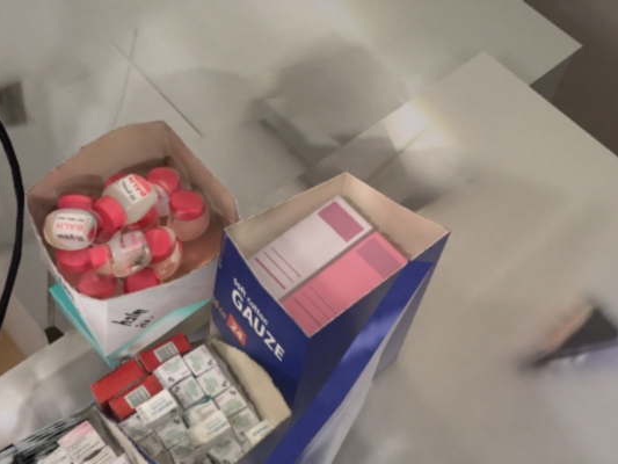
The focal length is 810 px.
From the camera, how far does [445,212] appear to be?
38.69 inches

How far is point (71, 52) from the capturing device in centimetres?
116.0

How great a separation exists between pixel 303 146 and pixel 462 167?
0.723 feet

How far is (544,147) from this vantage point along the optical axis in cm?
104.9

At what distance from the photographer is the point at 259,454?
0.64 metres

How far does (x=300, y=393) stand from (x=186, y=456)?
0.12m

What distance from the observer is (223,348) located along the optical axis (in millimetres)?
756

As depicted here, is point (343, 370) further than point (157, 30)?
No

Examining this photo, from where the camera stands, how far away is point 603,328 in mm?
917

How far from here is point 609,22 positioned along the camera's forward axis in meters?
1.93

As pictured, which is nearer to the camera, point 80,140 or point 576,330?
point 576,330

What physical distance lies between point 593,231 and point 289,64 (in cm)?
48.7

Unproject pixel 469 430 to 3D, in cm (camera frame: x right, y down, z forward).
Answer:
(16.6, 20.6, 84.1)

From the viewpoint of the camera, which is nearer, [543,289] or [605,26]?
[543,289]

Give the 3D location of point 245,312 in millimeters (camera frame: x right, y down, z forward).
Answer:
(-53, 67, 673)

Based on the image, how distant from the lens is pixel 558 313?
3.027 feet

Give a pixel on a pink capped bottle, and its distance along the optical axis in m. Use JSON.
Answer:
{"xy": [131, 201], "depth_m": 0.718}

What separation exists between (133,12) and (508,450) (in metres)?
0.81
